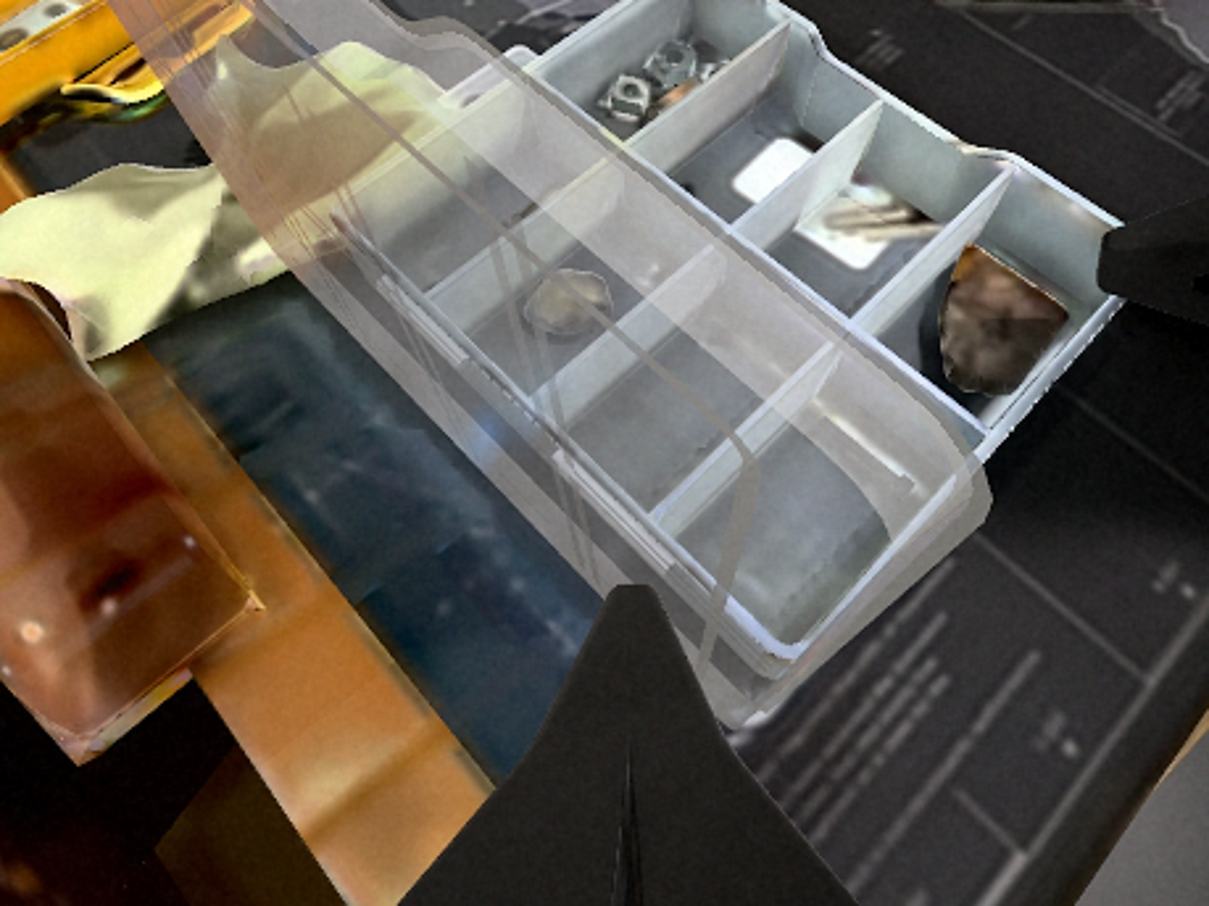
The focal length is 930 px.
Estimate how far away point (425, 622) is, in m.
0.174
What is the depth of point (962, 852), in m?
0.154
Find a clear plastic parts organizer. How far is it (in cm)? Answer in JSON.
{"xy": [770, 504], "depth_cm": 5.8}
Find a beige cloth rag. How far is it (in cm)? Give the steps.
Location: (122, 222)
Endpoints: (73, 187), (140, 336)
Size in pixels = sqrt((140 - 73)^2 + (336 - 187)^2) = 163 px
Real size: about 3.4 cm
Depth = focal length * real size / size in pixels = 930 * 3.4 / 163 = 19.4 cm
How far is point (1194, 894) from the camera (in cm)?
61.5
